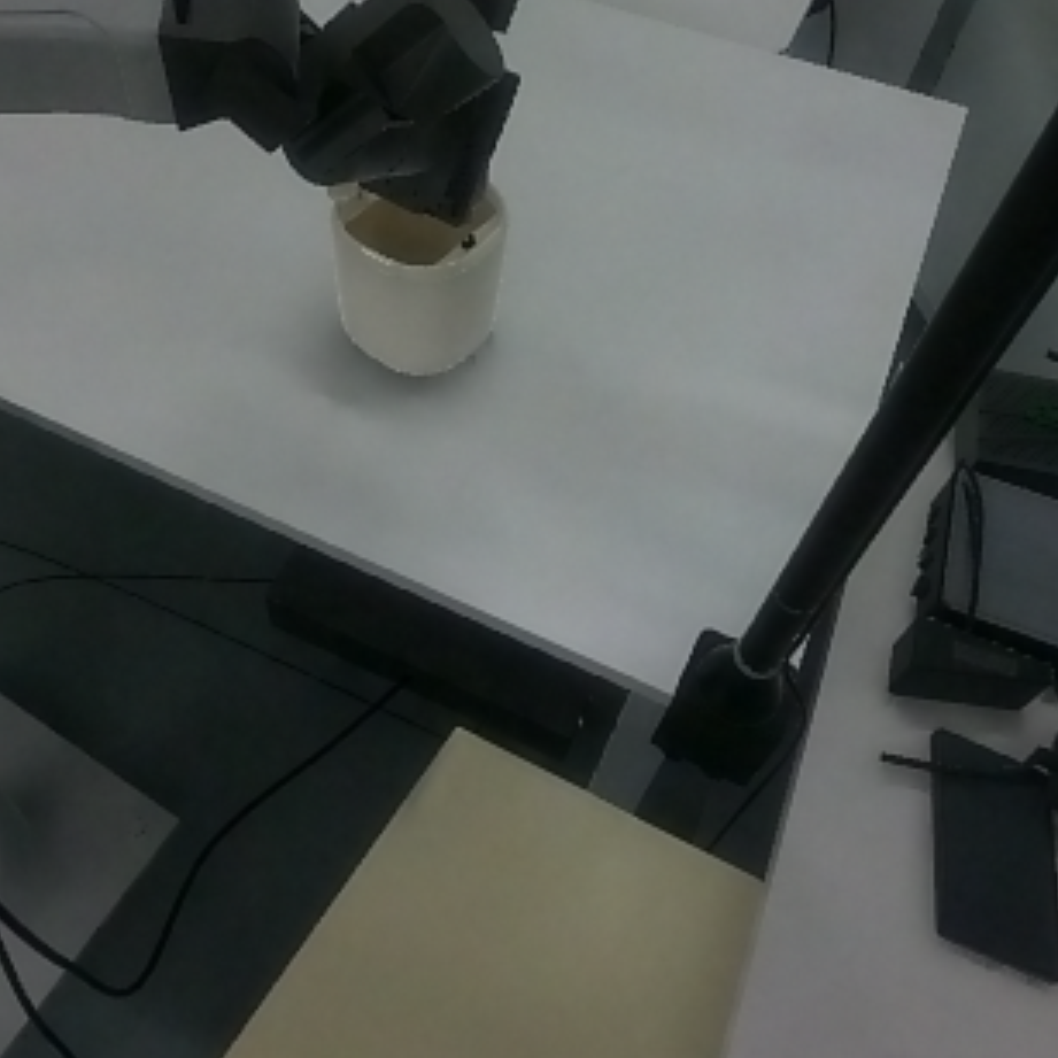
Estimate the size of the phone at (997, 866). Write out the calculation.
Real span ≈ 12.2 cm
Edges: (995, 779), (1001, 964)
Span in the image = √((1001 - 995)² + (964 - 779)²) = 185 px
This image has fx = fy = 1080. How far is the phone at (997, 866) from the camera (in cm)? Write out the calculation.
Depth = focal length × real span / span in the image = 1080 × 12.2 / 185 = 71.2 cm
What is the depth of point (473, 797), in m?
0.784
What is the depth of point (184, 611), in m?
1.642
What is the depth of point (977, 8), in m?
1.710
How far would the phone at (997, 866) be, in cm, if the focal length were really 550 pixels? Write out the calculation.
Depth = focal length × real span / span in the image = 550 × 12.2 / 185 = 36.3 cm
